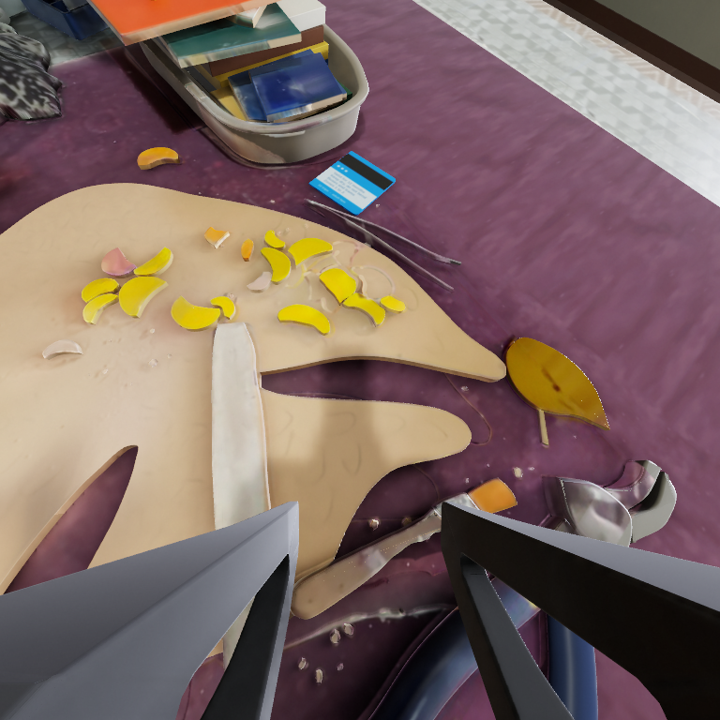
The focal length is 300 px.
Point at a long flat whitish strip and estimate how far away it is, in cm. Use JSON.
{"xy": [241, 407], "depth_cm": 16.3}
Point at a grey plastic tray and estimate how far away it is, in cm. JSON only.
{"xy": [319, 139], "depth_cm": 23.8}
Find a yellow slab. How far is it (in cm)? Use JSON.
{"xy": [222, 78], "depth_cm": 22.9}
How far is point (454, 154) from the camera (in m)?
0.270
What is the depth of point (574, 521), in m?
0.153
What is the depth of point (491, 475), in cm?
17.1
